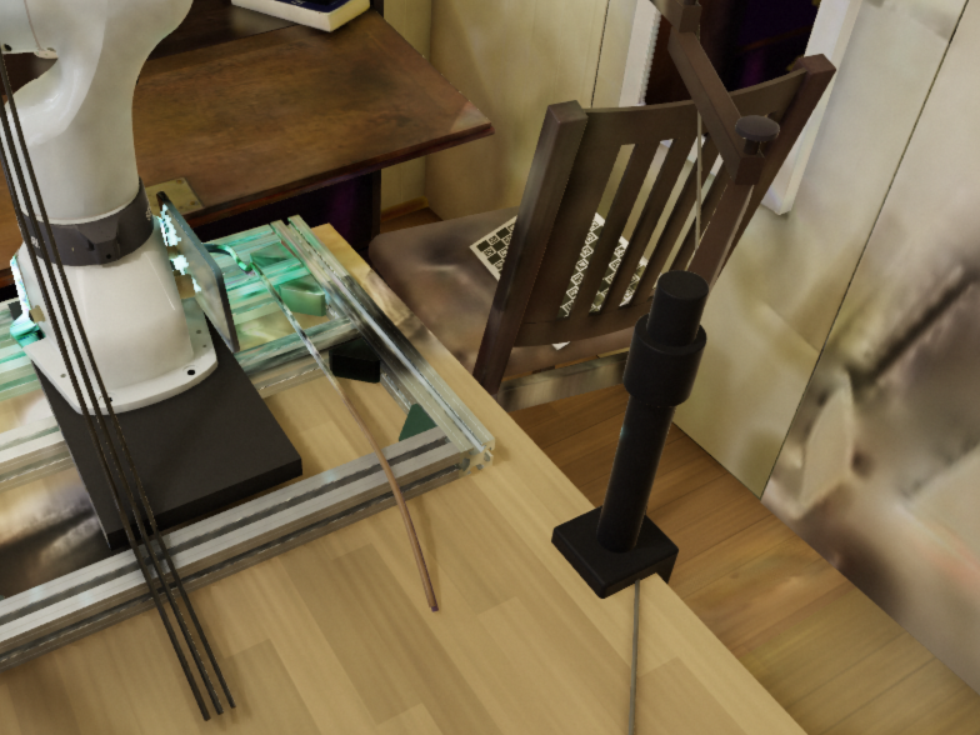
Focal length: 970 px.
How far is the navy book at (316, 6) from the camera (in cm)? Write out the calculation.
True size ≈ 21.1 cm
Opposite edges: (235, 5), (368, 8)
Size in pixels = √((368 - 235)² + (8 - 5)²) = 133 px
Distance from the camera = focal length × true size / size in pixels = 970 × 21.1 / 133 = 153.9 cm
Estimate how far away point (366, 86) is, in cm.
137.9
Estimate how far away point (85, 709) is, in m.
0.72
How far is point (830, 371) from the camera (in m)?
1.55
